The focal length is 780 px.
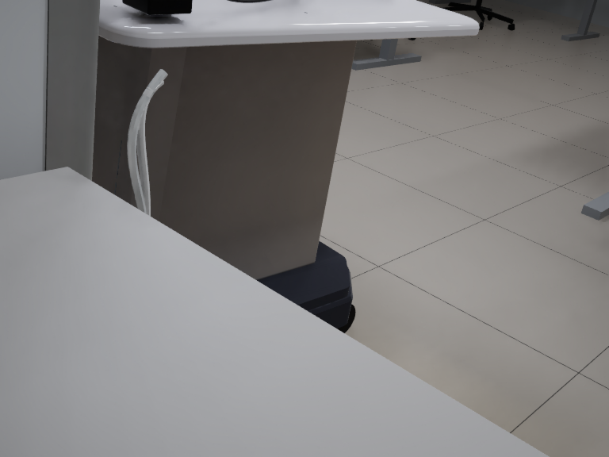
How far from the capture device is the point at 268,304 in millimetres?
472

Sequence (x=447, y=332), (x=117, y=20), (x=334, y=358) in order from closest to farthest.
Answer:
(x=334, y=358)
(x=117, y=20)
(x=447, y=332)

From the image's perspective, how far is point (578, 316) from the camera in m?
2.117

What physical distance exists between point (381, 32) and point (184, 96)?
35.3cm

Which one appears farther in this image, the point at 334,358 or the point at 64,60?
the point at 64,60

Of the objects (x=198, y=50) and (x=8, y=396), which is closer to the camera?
(x=8, y=396)

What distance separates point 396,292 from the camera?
6.808 ft

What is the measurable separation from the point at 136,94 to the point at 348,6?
0.410 meters

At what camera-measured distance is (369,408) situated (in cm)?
39.7

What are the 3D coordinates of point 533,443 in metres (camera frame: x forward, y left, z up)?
(1.591, -0.467, -0.439)

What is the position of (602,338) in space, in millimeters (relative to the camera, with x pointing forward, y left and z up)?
(2028, -774, -286)

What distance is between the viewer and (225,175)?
1489 millimetres

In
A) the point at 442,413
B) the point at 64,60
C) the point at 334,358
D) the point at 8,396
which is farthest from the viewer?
the point at 64,60

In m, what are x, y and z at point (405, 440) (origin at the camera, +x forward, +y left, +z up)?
(0.379, -0.049, -0.103)

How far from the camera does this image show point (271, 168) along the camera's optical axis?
156.8 cm

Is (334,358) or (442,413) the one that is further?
(334,358)

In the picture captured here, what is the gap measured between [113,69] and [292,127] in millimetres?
410

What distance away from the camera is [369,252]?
2264mm

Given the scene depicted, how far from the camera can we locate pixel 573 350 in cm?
195.1

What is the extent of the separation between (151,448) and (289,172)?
1.280 metres

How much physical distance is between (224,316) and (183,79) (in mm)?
940

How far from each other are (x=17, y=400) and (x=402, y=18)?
3.728 ft

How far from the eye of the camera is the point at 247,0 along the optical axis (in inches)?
46.11
